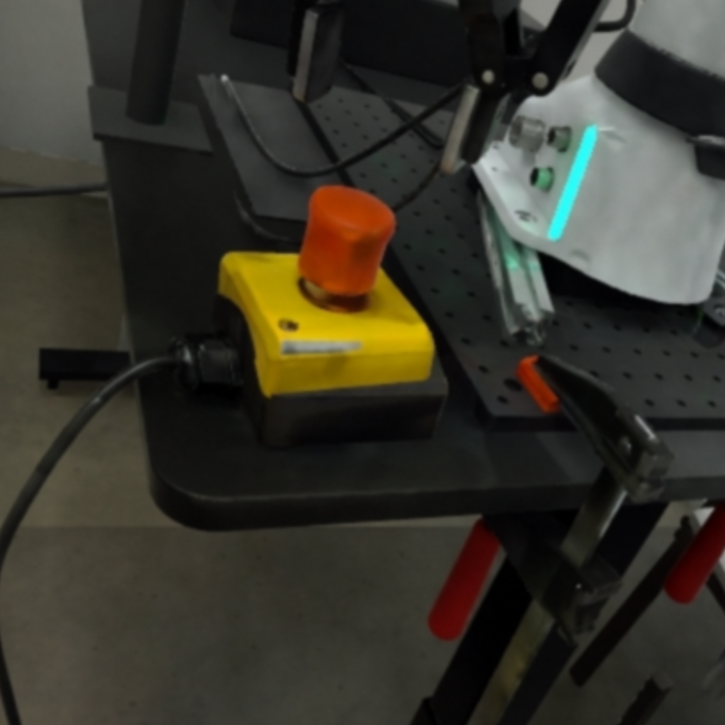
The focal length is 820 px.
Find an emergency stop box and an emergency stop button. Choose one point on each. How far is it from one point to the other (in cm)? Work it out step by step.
Emergency stop box: pixel (320, 363), depth ≈ 34.0 cm
Emergency stop button: pixel (350, 238), depth ≈ 33.3 cm
Difference in the image plane ≈ 5.3 cm
Depth difference = 34.0 - 33.3 = 0.7 cm
Distance = sqrt(difference in the image plane^2 + depth difference^2) = sqrt(5.3^2 + 0.7^2) = 5.3 cm
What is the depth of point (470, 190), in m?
0.66
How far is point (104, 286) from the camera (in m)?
1.77
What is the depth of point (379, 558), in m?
1.42
